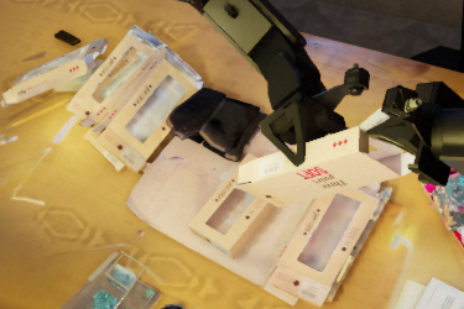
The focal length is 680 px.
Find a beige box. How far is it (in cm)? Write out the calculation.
Pixel: (27, 80)
Endpoints: (2, 96), (104, 50)
Apparent size = sqrt((104 - 2)^2 + (96 - 50)^2) = 112 px
Real size ≈ 23.7 cm
Distance = focal length * real size / apparent size = 680 * 23.7 / 112 = 143.9 cm
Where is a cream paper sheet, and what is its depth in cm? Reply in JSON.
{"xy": [405, 307], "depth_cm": 105.9}
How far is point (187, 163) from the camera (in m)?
1.288
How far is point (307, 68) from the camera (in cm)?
97.9
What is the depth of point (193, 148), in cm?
130.4
